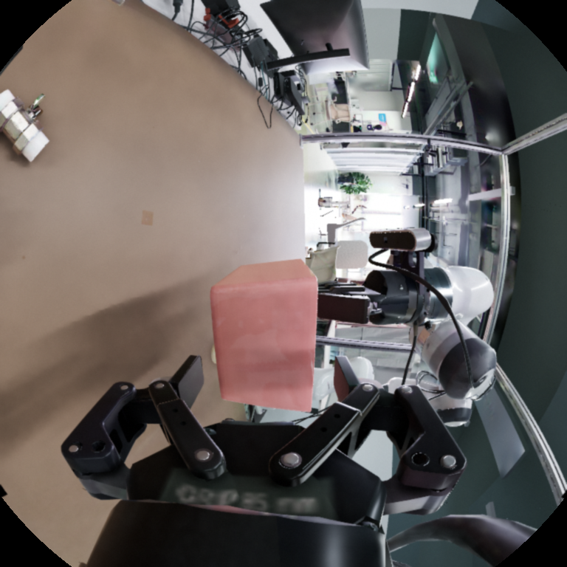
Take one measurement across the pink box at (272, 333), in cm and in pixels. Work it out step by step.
Actual size: about 7.0 cm
Endpoints: (212, 331), (315, 335)
Apparent size = sqrt((315 - 212)^2 + (335 - 331)^2) = 103 px
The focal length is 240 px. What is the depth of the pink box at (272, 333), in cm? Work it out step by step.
Depth = focal length * actual size / apparent size = 240 * 7.0 / 103 = 16.3 cm
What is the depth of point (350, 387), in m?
0.109
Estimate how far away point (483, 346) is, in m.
0.256
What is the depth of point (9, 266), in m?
0.148
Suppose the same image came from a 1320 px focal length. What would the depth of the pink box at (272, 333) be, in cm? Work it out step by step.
Depth = focal length * actual size / apparent size = 1320 * 7.0 / 103 = 89.7 cm
